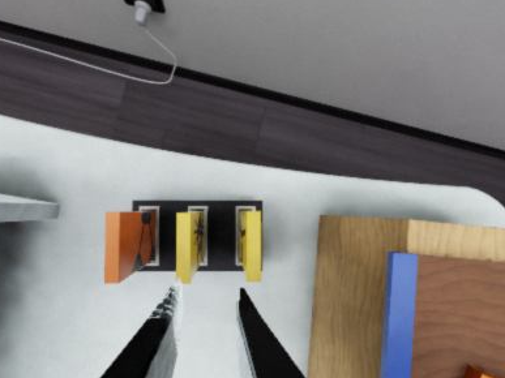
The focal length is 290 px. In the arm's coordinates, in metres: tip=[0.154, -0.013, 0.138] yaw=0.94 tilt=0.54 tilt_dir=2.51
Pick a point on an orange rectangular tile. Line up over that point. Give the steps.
Orange rectangular tile: pixel (135, 241)
Spot straight below the gripper: (217, 257)
Gap right in the picture ≈ -0.045 m
Gap up in the picture ≈ 0.016 m
Picture right, in the arm's axes = (cos(yaw), sin(yaw)) = (cos(0.94), sin(0.94)) = (0.590, 0.808)
Picture up, in the arm's axes = (-sin(yaw), cos(yaw)) = (-0.808, 0.590)
Move = gap right × picture right + gap up × picture up = -0.045 × (0.590, 0.808) + 0.016 × (-0.808, 0.590) = (-0.039, -0.027) m
New position = tip + move = (0.154, -0.013) + (-0.039, -0.027) = (0.115, -0.040) m
Distance to move = √((-0.039)² + (-0.027)²) = 0.047 m
Lined up to begin with (within 0.02 m)? 0.047 ≥ 0.02, so no
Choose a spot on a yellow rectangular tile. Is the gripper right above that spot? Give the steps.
Yellow rectangular tile: pixel (247, 222)
Spot straight below the gripper: (217, 257)
Gap right in the picture ≈ 0.016 m
Gap up in the picture ≈ 0.027 m
Picture right, in the arm's axes = (cos(yaw), sin(yaw)) = (cos(0.94), sin(0.94)) = (0.590, 0.808)
Picture up, in the arm's axes = (-sin(yaw), cos(yaw)) = (-0.808, 0.590)
Move = gap right × picture right + gap up × picture up = 0.016 × (0.590, 0.808) + 0.027 × (-0.808, 0.590) = (-0.012, 0.029) m
New position = tip + move = (0.154, -0.013) + (-0.012, 0.029) = (0.142, 0.016) m
Distance to move = √((-0.012)² + 0.029²) = 0.031 m
Lined up (within 0.02 m)? 0.031 ≥ 0.02, so no
